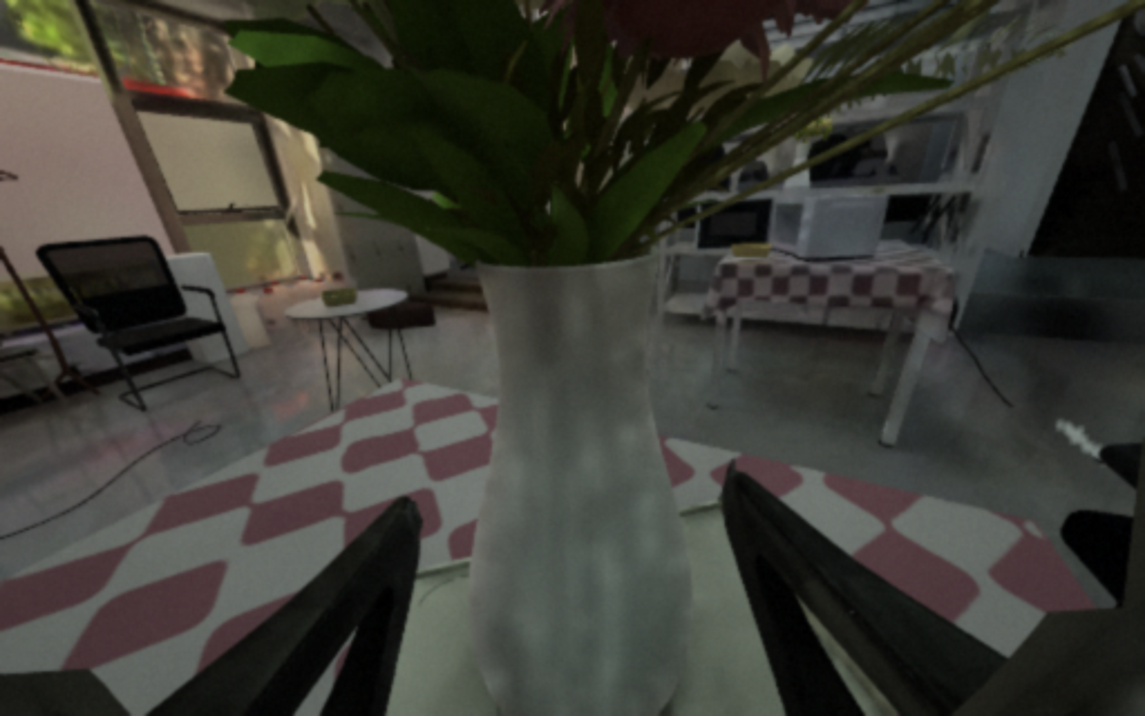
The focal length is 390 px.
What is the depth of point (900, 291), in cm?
147.2
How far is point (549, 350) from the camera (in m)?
0.112
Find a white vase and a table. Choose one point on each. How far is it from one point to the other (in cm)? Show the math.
White vase: at (618, 558), depth ≈ 12.8 cm
Table: at (918, 280), depth ≈ 143.2 cm
Offset across the image ≈ 131.1 cm
Depth offset = 143.2 - 12.8 = 130.4 cm
Distance = √(offset across the image² + depth offset²) = √(131.1² + 130.4²) = 184.9 cm
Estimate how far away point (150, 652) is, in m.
0.281
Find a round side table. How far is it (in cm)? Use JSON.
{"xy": [388, 298], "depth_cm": 183.7}
